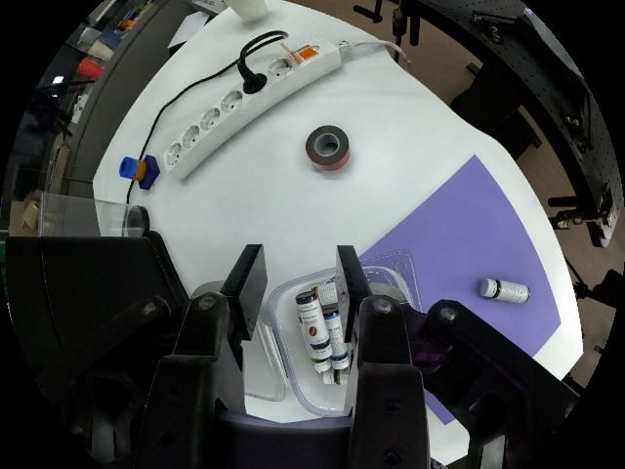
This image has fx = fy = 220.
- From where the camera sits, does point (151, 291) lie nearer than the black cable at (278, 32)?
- no
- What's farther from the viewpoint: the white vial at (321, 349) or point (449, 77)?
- point (449, 77)
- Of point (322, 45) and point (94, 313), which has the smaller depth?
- point (94, 313)
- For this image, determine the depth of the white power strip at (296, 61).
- 8.7 inches
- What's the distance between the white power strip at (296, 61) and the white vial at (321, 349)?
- 14.0 inches
